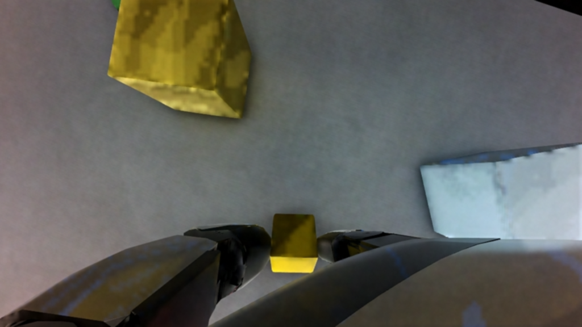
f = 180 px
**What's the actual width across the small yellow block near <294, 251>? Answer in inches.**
1.1 inches.

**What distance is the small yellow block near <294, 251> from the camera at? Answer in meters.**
0.106 meters.

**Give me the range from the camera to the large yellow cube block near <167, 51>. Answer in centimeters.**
10.0 centimeters.

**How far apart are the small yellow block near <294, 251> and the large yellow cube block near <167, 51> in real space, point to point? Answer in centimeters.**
13.5 centimeters.

